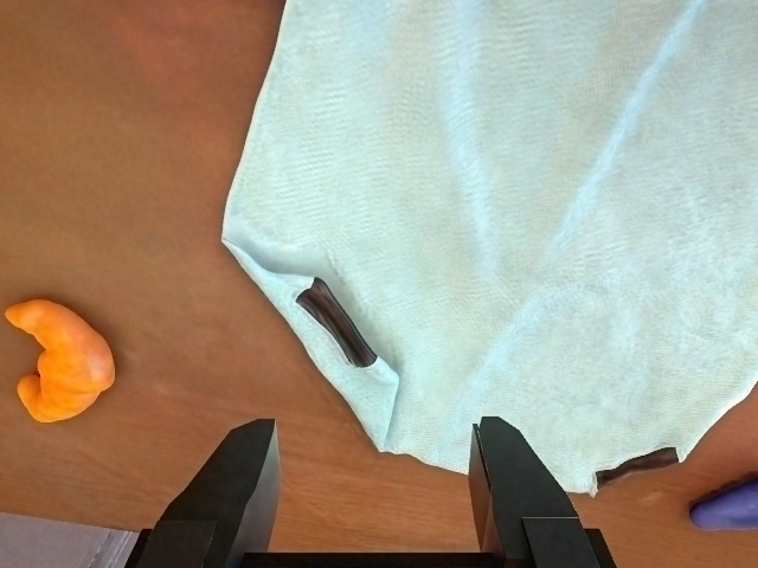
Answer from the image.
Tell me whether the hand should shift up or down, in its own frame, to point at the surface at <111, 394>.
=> Down.
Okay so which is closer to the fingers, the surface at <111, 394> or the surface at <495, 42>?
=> The surface at <495, 42>.
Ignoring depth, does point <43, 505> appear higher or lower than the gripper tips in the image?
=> Lower.
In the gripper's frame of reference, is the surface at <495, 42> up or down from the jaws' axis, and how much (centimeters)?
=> Up: 9.7 cm.
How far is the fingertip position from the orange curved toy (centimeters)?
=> 16.7 cm.
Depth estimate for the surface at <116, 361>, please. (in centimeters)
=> 24.9 cm.
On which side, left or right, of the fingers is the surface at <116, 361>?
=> Left.
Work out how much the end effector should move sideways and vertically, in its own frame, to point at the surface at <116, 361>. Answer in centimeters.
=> Left: 13.5 cm and down: 5.1 cm.
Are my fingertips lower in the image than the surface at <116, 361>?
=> Yes.
